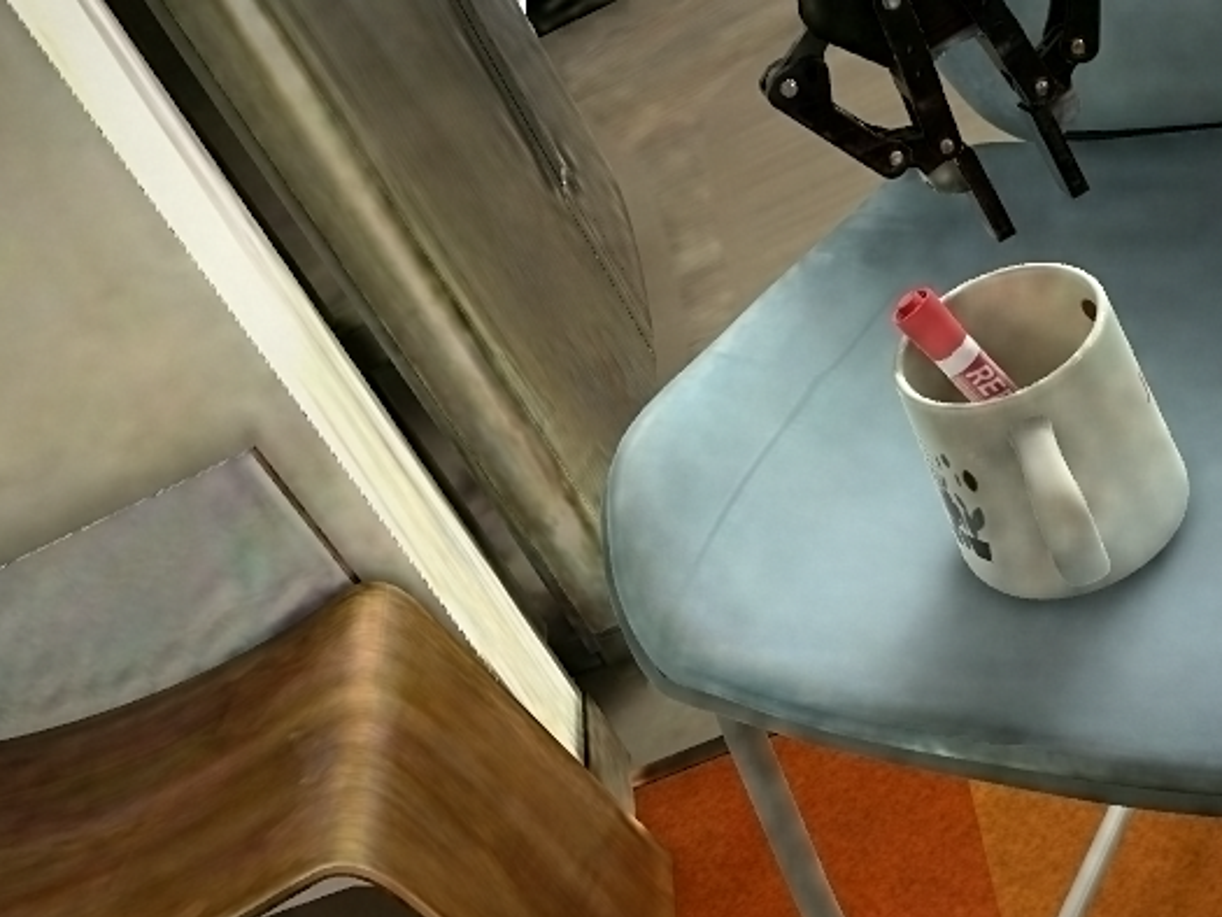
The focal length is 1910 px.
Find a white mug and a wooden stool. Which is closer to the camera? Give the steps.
White mug: at (1078, 515), depth ≈ 68.9 cm
Wooden stool: at (143, 876), depth ≈ 131.5 cm
Comparison: 68.9 < 131.5
Closer: white mug
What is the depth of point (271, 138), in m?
1.490
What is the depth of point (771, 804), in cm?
94.2
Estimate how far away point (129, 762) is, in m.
1.437
